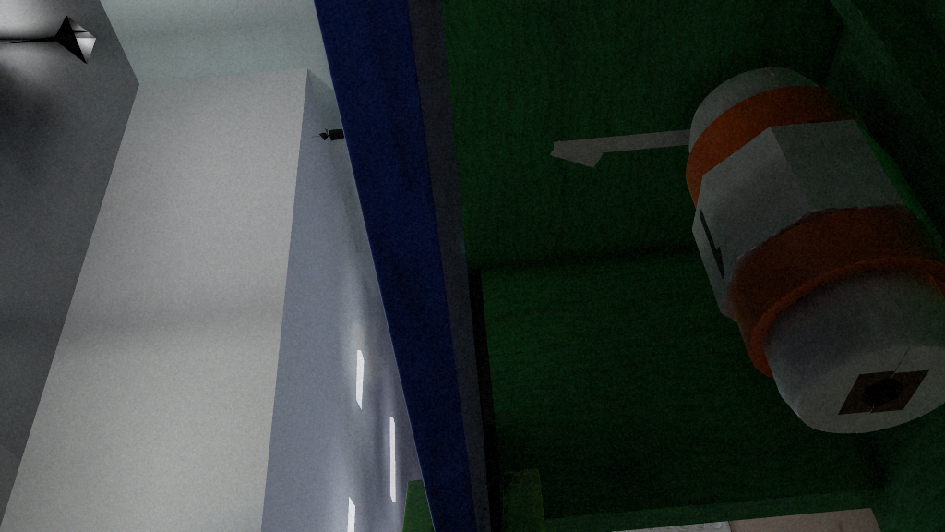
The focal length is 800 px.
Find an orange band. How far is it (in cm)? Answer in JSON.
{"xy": [810, 256], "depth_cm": 23.4}
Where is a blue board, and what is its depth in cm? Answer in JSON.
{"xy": [424, 324], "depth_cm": 7.6}
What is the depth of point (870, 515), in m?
0.346
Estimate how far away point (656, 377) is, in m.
0.345
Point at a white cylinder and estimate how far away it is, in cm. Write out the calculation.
Location: (835, 316)
Edge pixels: (776, 382), (907, 333)
Apparent size = √((907 − 776)² + (382 − 333)²) = 140 px
Actual size ≈ 4.0 cm
Distance from the camera = focal length × actual size ÷ apparent size = 800 × 4.0 ÷ 140 = 22.9 cm
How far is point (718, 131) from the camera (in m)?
0.284
